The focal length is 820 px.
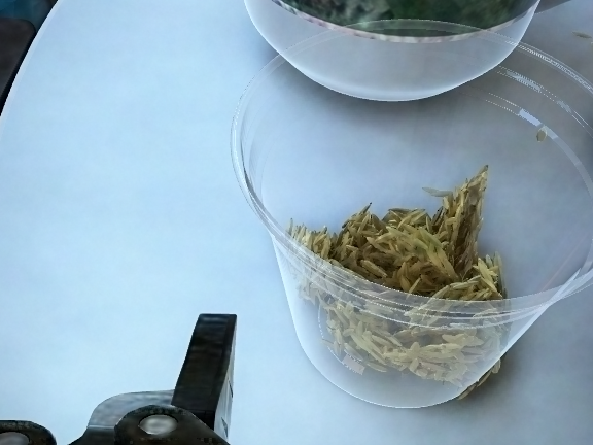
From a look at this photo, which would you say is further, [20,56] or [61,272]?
[20,56]

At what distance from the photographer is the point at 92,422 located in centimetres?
12.0

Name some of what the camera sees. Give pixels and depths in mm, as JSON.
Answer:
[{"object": "clear cup", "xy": [515, 98], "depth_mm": 223}]

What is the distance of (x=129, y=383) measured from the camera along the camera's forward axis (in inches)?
8.89

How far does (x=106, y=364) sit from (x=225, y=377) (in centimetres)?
10.9

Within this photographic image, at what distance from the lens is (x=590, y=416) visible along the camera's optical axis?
0.226m

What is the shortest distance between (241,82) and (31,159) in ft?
0.273

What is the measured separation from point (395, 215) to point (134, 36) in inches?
6.29

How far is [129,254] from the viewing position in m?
0.256

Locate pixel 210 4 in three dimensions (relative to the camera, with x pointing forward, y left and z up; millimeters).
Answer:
(348, 36, 92)

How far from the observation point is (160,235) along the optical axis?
0.262m

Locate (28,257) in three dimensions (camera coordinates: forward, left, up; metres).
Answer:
(0.253, 0.082, -0.011)

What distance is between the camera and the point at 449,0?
25.5 cm

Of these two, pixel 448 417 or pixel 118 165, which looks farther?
pixel 118 165

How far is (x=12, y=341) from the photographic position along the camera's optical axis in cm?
23.3

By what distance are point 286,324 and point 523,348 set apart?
7.0 cm

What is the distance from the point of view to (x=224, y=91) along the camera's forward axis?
0.311 m

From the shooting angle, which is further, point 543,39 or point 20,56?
point 20,56
